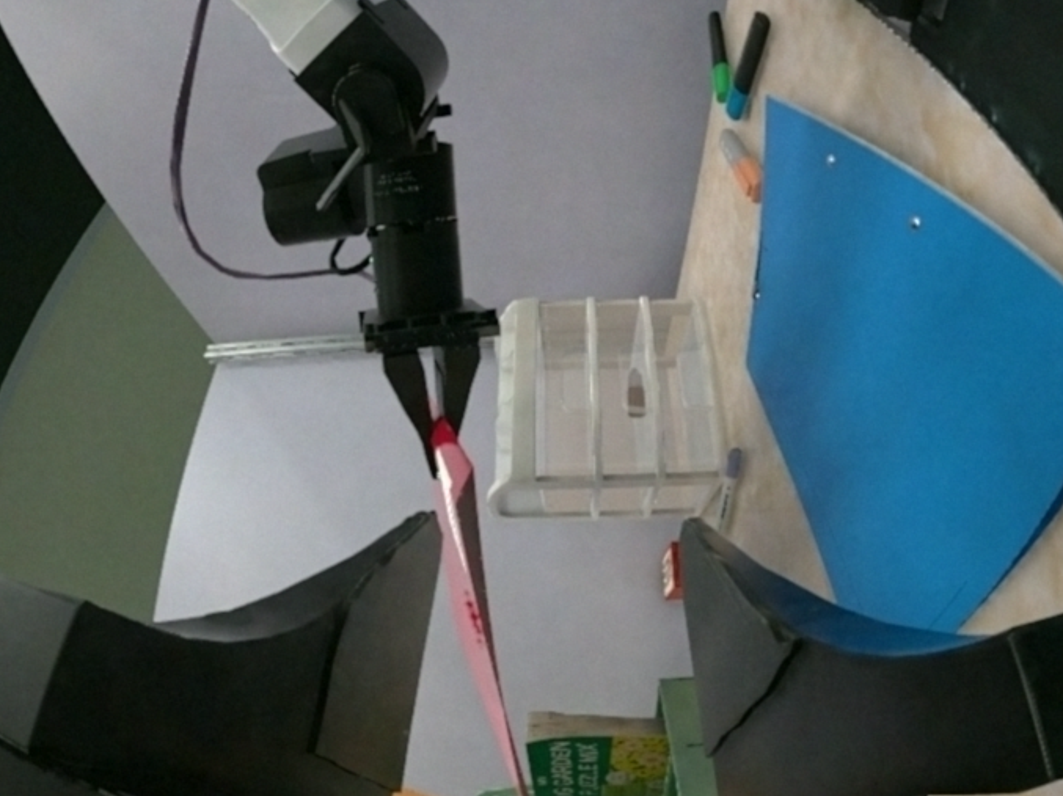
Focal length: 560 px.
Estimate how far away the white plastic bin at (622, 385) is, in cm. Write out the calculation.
True span ≈ 25.2 cm
Opposite edges: (497, 410), (720, 407)
Span in the image = √((720 − 497)² + (410 − 407)²) = 223 px
Distance = focal length × true span / span in the image = 560 × 25.2 / 223 = 63.3 cm
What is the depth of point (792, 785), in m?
0.067
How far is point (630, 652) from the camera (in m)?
0.755
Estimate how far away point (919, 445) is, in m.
0.208
